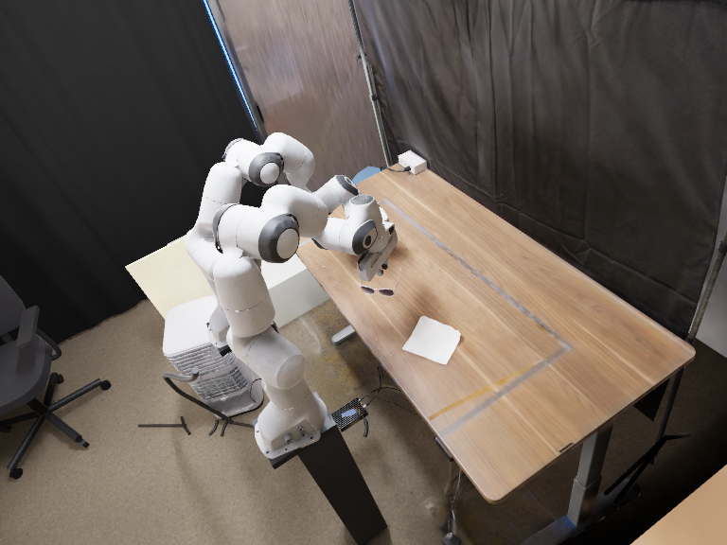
**Question:** For a 0.3 meters opening, is the white paper narrow enough?
**Answer:** Yes

**Question:** For my depth test, please say which of the white box at (419, 163) and the white paper is the farther object.
**Answer:** white box

